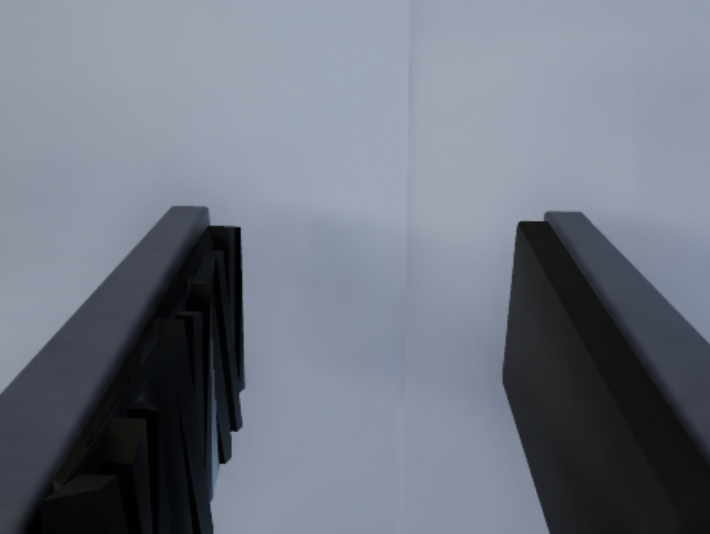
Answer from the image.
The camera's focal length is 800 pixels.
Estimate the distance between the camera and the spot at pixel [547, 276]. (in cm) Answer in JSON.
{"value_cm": 6.8}
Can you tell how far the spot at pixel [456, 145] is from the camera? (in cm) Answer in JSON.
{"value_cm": 10.6}
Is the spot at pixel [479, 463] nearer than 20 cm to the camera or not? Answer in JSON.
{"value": true}
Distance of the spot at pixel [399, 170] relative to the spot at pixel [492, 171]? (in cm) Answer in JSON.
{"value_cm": 1.2}
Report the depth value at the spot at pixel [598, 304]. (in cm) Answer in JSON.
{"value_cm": 6.2}
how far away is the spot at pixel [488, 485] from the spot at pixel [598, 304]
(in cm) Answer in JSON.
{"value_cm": 5.1}
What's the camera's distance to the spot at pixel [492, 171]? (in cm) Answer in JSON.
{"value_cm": 10.6}
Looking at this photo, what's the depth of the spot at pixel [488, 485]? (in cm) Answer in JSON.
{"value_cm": 10.6}
